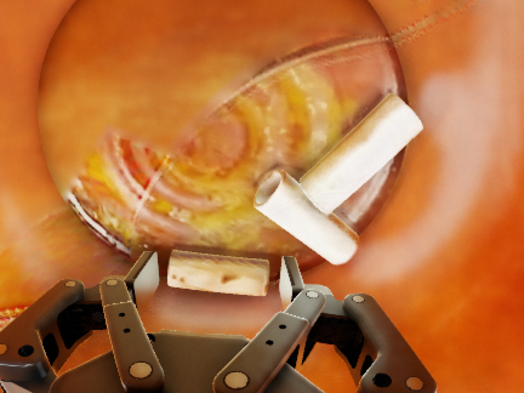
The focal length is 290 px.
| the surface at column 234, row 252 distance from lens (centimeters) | 17 |
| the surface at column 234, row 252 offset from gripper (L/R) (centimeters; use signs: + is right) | 1 |
